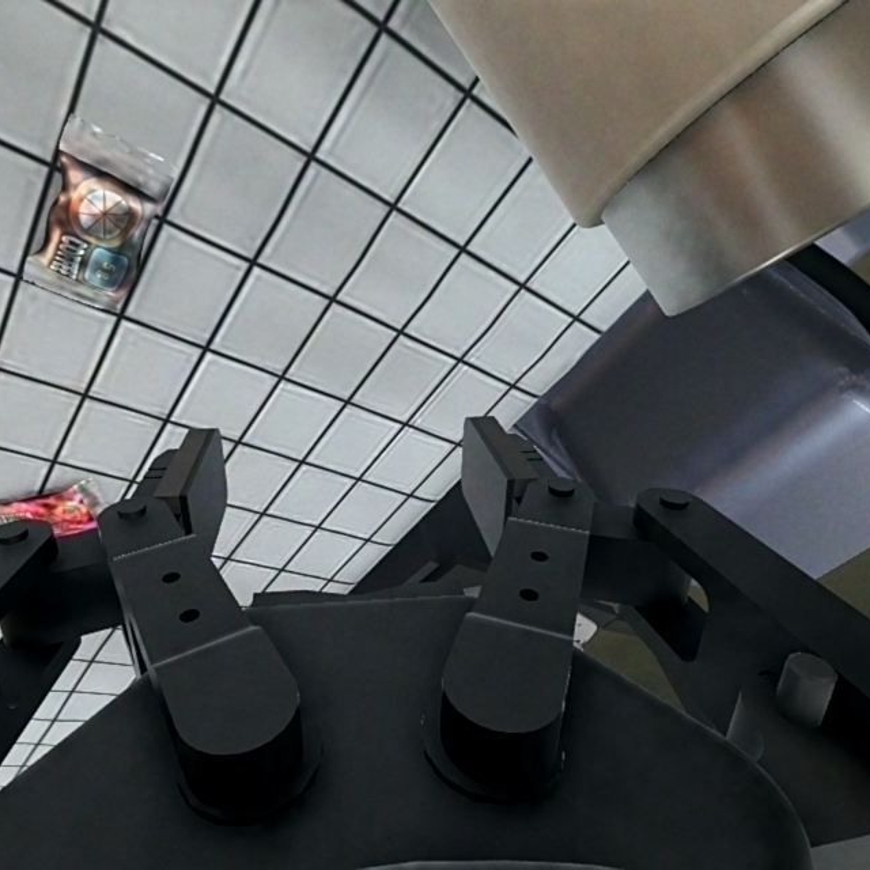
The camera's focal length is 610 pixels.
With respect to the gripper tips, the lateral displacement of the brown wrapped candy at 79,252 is 9.4 cm left.
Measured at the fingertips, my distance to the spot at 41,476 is 22.0 cm.
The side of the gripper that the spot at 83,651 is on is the left.
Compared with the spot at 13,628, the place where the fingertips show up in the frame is higher.
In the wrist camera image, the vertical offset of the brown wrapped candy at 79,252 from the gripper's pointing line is 4.0 cm up.
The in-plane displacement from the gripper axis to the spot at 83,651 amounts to 17.9 cm left and 24.1 cm down.
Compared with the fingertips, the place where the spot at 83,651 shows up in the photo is lower.
